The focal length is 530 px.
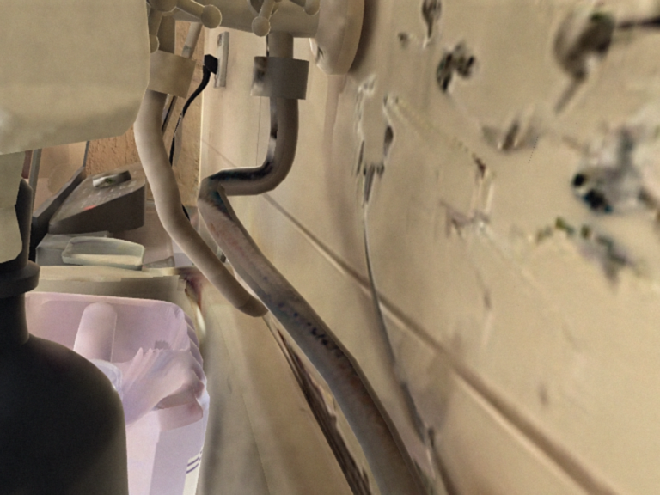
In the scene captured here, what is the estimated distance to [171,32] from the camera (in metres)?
0.28

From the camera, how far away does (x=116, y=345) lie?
0.48 m

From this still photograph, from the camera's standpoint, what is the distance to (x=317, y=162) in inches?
14.68

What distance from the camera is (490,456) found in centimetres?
17.7

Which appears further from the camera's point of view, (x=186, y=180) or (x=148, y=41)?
(x=186, y=180)

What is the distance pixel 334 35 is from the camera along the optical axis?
0.926ft

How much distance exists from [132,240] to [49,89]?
2.555 ft

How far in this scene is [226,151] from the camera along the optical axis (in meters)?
0.83

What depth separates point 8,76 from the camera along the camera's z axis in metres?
0.10

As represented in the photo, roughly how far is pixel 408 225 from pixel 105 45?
0.512 feet

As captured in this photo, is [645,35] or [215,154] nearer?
[645,35]

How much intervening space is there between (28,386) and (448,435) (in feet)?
0.51

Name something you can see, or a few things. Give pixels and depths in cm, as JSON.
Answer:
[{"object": "narrow vertical bar", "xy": [222, 78], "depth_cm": 82.8}, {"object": "grey hose", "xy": [363, 400], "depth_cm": 22.0}]

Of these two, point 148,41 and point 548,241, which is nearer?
point 148,41

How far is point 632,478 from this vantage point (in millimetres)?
125

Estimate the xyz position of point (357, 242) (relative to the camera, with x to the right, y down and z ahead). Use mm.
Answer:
(15, -3, 297)

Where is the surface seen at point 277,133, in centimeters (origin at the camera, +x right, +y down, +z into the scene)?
(-3.1, -6.7, 30.8)

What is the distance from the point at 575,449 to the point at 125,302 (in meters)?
0.43
